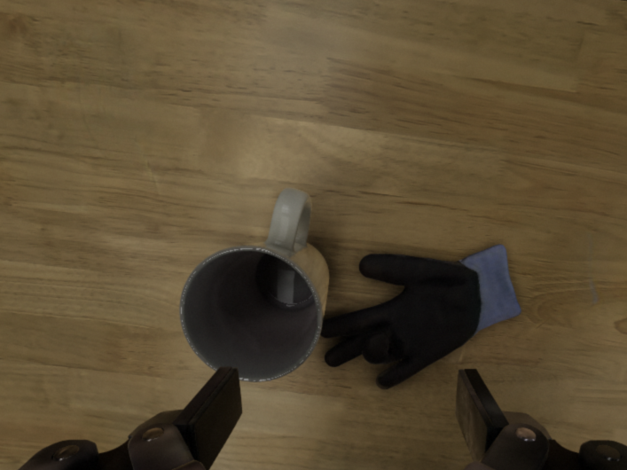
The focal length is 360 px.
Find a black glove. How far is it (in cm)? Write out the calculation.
Pixel: (450, 293)
Edge pixels: (326, 352), (505, 249)
Span in the image = sqrt((505 - 326)^2 + (352 - 249)^2) = 207 px
True span ≈ 19.1 cm
Distance from the camera = focal length * true span / span in the image = 360 * 19.1 / 207 = 33.2 cm
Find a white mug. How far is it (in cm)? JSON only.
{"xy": [268, 289], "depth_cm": 32.9}
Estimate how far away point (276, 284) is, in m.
0.327
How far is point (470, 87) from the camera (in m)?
0.299
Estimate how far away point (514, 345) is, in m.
0.352
